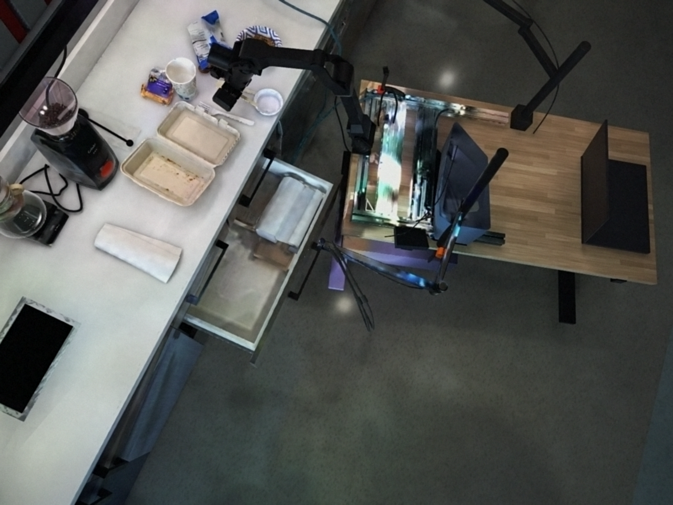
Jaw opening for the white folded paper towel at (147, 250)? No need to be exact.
Maybe 0.1 m.
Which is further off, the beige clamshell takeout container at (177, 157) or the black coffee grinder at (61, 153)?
The farther one is the beige clamshell takeout container.
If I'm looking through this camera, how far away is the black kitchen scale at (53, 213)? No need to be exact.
About 1.5 m.
